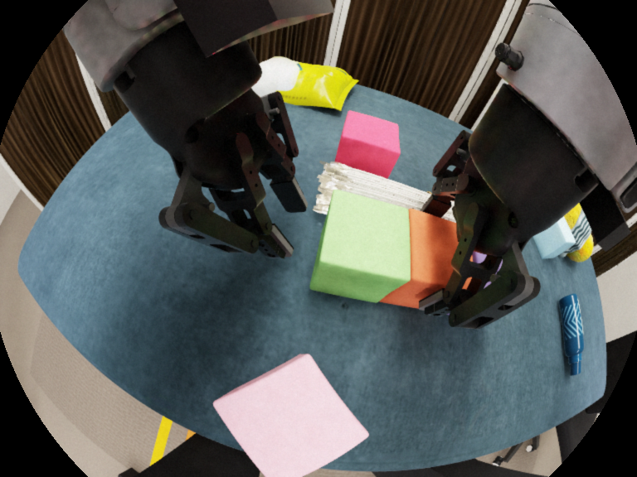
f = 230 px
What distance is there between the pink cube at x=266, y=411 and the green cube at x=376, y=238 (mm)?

143 mm

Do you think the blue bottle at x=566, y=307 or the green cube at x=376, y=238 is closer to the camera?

The green cube

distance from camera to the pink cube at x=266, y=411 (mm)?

103 mm

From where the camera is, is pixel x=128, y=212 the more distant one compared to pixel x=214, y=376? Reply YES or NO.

YES

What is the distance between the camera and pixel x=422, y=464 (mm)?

133 mm

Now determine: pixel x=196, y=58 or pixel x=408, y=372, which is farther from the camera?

Pixel x=408, y=372

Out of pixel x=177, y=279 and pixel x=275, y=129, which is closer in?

Pixel x=275, y=129

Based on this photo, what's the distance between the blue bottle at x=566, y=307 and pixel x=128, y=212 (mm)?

712 mm

